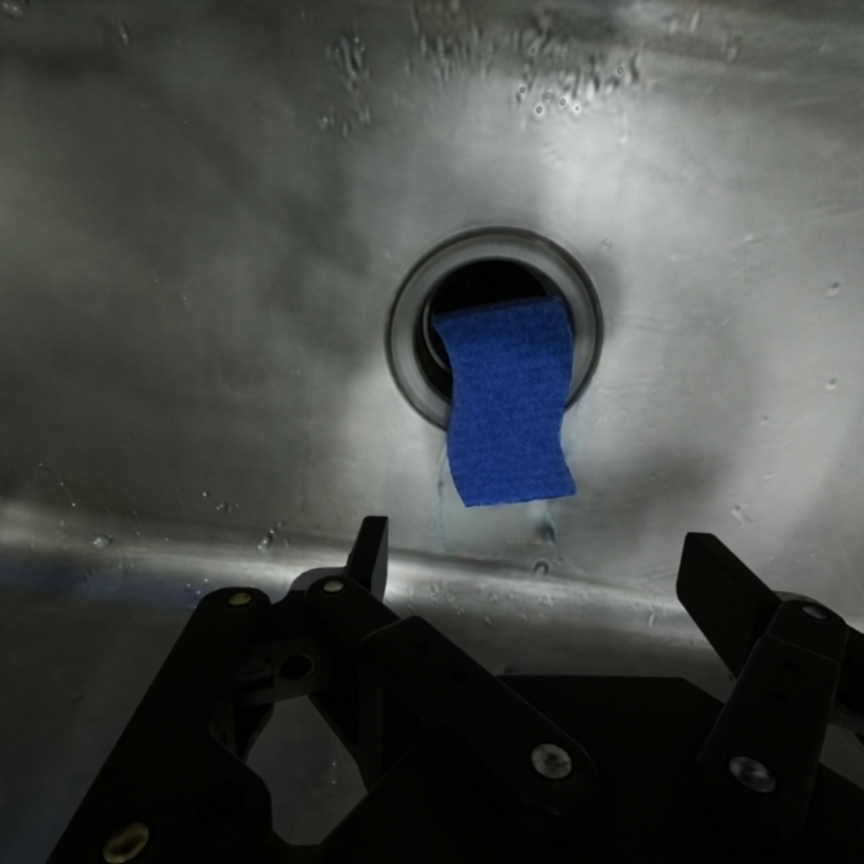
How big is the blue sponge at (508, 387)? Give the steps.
Actual size ≈ 11.4 cm
Opposite edges: (498, 301), (522, 501)
Size in pixels = sqrt((522 - 498)^2 + (501 - 301)^2) = 201 px
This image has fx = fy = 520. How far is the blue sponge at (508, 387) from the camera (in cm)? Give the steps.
Depth = focal length * actual size / size in pixels = 520 * 11.4 / 201 = 29.5 cm
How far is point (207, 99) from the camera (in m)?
0.240
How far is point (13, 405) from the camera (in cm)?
31.1
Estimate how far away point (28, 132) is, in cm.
25.0
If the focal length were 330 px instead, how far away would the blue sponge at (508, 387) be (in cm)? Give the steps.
Depth = focal length * actual size / size in pixels = 330 * 11.4 / 201 = 18.7 cm
